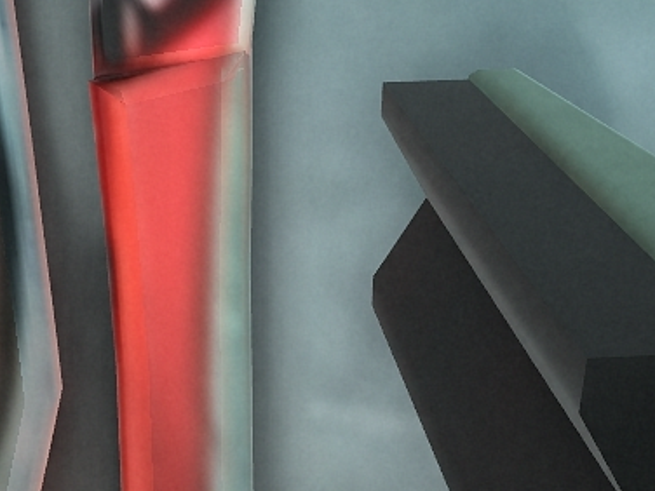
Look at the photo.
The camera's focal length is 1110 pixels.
**Question:** Find the depth of point (345, 105). A rough figure will do.
**Answer:** 0.13 meters

**Question:** What's the distance to point (54, 7) from the camera position? A rough figure will do.
**Answer:** 0.12 meters

**Question:** Say whether point (256, 174) is located less than 0.2 meters from the camera that shot this. True or false?
**Answer:** True

**Question:** what depth is point (323, 349) at
A rough figure will do.
**Answer:** 0.13 meters

**Question:** Distance between point (558, 72) and point (256, 174) please
A rough figure will do.
**Answer:** 0.04 meters

